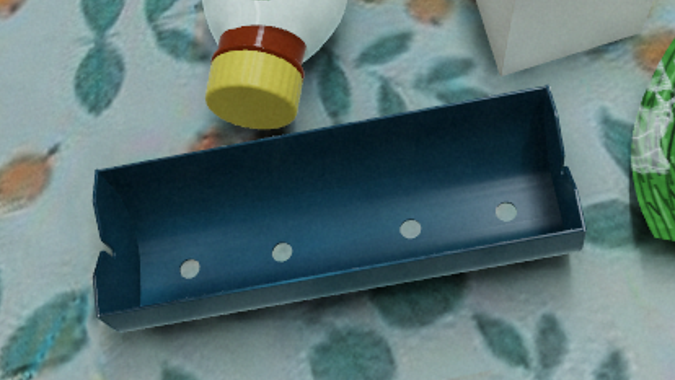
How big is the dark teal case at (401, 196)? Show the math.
Real size ≈ 17.7 cm
Edges: (102, 249), (568, 167)
Apparent size = √((568 − 102)² + (249 − 167)²) = 473 px
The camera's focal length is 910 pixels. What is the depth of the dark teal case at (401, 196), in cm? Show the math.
Distance from the camera = focal length × real size / apparent size = 910 × 17.7 / 473 = 34.1 cm
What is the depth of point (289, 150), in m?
0.342
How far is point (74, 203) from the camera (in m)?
0.380
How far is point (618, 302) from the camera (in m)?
0.333
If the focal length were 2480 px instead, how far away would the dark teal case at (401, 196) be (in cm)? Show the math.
Distance from the camera = focal length × real size / apparent size = 2480 × 17.7 / 473 = 92.8 cm
